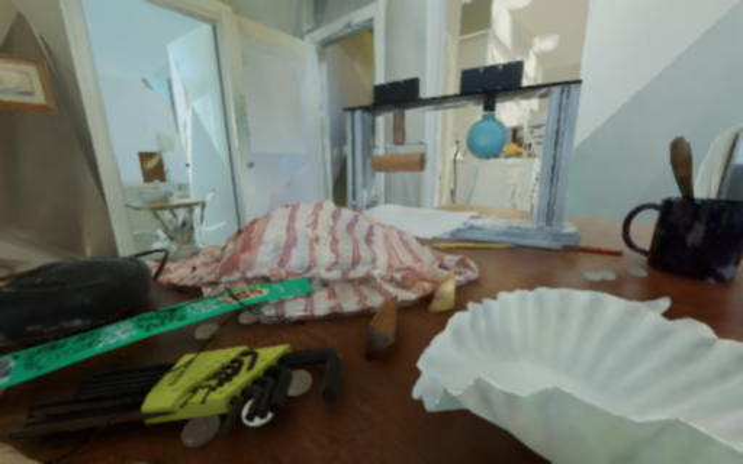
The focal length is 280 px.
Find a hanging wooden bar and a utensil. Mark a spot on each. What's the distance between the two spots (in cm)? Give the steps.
Hanging wooden bar: at (380, 161), depth ~ 62.2 cm
Utensil: at (678, 152), depth ~ 32.6 cm
Difference across the image ~ 34.1 cm
Depth difference = 62.2 - 32.6 = 29.6 cm
Straight-line distance = sqrt(difference across the image**2 + depth difference**2) = sqrt(34.1**2 + 29.6**2) = 45.2 cm
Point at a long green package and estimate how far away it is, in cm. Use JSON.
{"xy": [45, 358], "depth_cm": 18.6}
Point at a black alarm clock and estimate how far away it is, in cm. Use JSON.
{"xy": [44, 303], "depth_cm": 22.1}
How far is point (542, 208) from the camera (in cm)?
47.2
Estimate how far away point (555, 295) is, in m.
0.222
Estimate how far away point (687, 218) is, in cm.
35.2
